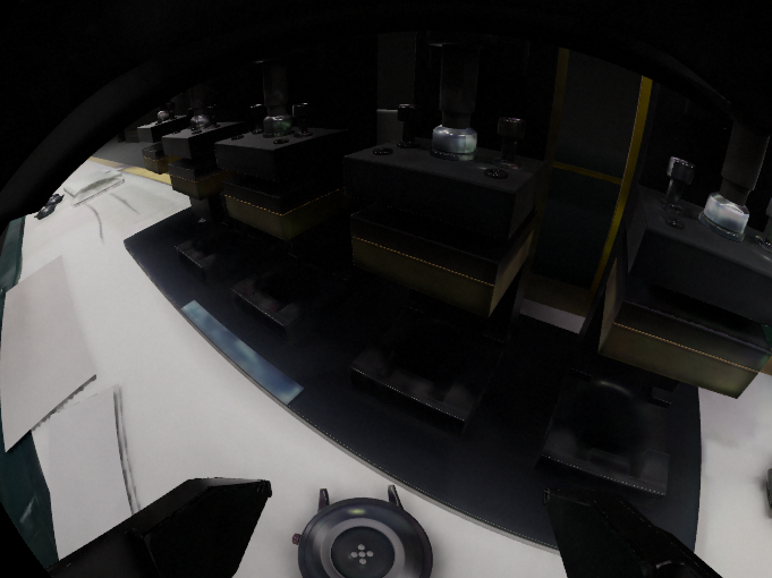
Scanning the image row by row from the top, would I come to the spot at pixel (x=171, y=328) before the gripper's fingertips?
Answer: yes
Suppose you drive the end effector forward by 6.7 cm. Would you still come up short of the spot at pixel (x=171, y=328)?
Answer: yes
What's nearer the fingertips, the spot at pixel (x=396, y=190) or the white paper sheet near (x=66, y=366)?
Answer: spot at pixel (x=396, y=190)
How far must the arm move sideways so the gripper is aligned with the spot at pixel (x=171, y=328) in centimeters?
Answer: 17.6 to the left
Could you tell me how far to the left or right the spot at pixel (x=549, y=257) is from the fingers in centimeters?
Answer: 11.9 to the right
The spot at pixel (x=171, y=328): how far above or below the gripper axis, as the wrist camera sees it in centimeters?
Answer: 3.7 up
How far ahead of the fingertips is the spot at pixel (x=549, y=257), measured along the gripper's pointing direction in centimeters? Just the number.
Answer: 21.2
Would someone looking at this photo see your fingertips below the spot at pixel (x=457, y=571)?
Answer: no
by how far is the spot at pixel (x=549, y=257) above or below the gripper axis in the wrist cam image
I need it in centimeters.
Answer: 10.2 up
